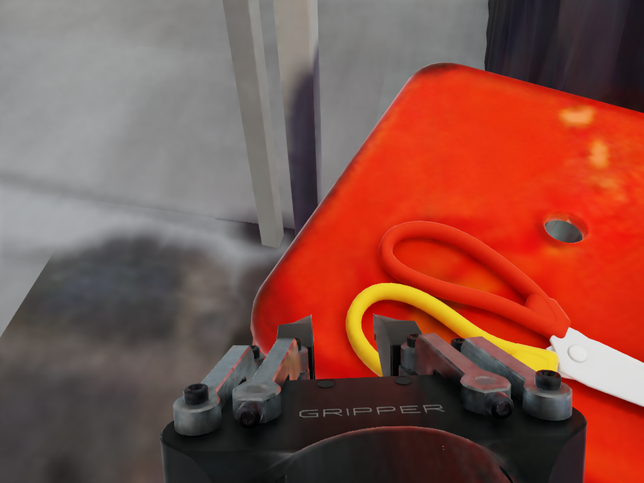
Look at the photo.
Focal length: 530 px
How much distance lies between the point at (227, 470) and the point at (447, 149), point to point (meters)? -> 0.281
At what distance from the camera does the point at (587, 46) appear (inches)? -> 18.9
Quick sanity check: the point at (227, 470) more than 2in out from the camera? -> Yep
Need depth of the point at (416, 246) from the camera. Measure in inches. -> 11.7
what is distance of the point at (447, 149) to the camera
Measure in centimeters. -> 34.5
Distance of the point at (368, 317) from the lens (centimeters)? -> 26.9
